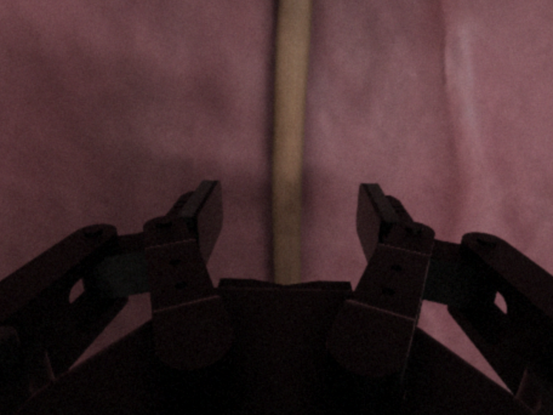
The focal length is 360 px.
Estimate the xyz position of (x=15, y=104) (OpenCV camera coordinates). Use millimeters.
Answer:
(-133, -55, 187)

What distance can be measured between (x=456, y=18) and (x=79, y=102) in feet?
0.608

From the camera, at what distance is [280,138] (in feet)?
0.560

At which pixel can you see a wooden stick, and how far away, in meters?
(291, 0), 0.145 meters

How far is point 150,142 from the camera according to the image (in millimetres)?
191

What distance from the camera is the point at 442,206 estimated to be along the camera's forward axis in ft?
0.635

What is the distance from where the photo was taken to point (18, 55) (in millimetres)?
176

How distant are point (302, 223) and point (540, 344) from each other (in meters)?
0.137

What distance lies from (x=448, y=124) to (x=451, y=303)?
10.4cm

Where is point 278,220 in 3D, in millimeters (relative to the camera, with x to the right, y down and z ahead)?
(2, 4, 189)

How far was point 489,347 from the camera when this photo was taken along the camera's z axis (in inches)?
3.62

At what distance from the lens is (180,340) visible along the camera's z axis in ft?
0.190

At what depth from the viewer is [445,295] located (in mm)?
104

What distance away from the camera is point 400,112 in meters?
0.176

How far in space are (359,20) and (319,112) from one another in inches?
1.77
